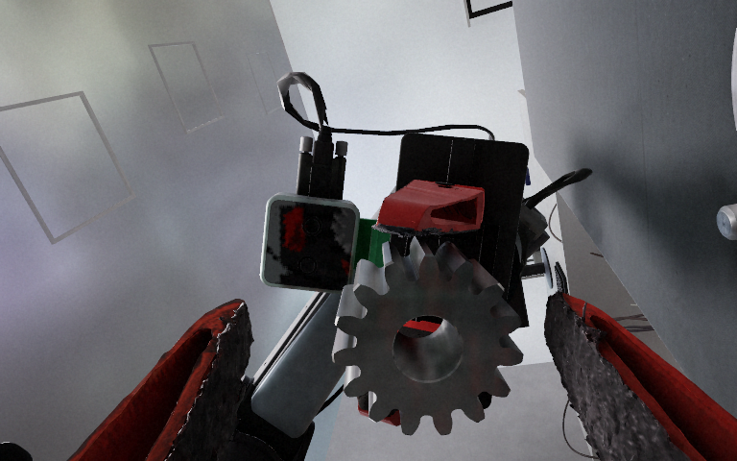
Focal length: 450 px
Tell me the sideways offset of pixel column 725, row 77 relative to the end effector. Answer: Right by 6.7 inches.
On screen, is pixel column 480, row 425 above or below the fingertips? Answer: Below.
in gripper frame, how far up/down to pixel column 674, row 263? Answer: Down by 4.3 inches.
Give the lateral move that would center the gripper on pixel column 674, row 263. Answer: Right by 8.6 inches.
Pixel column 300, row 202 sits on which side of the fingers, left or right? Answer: Left.
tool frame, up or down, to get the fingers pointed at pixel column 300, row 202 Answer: Down.
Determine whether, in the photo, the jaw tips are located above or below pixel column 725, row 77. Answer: Below.
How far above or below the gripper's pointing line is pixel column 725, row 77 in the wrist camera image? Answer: Up by 1.1 inches.
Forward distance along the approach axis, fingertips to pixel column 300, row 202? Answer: 4.2 inches.
